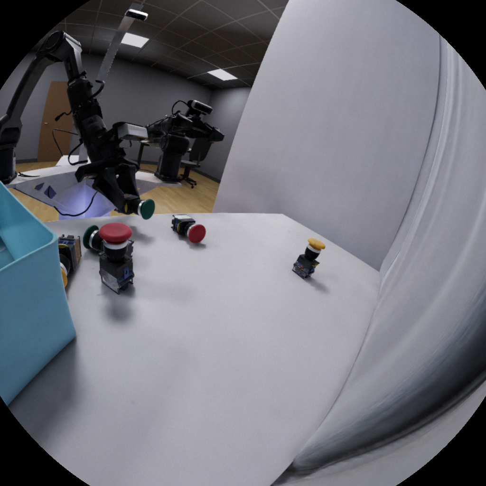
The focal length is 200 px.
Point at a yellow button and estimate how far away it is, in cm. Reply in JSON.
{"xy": [301, 268], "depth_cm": 37.7}
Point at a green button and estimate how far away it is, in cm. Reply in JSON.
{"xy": [145, 206], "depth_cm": 30.3}
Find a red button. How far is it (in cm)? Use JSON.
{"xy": [115, 277], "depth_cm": 18.7}
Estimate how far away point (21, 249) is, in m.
0.124
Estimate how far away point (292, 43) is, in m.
0.620
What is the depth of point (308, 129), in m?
0.690
